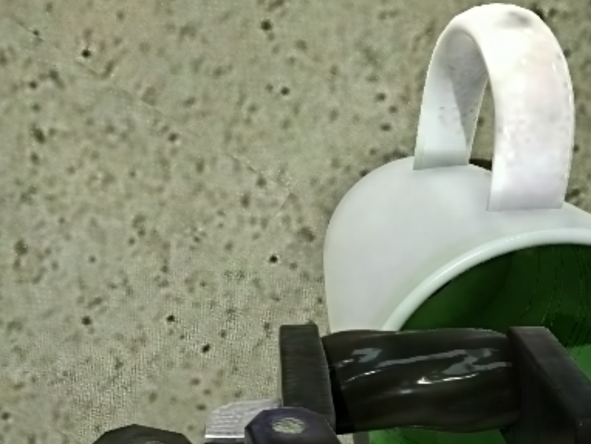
which of the spot at pixel [444, 105] and the spot at pixel [208, 64] does the camera see from farther away
=> the spot at pixel [208, 64]
What is the Euclidean distance between the spot at pixel [14, 45] and the spot at pixel [208, 64]? A rough figure will do. Say it as you would aloud.
=> seven centimetres
Quick one: depth of the spot at pixel [95, 410]? A rough figure will do. Say it as you would aloud.
=> thirty-six centimetres
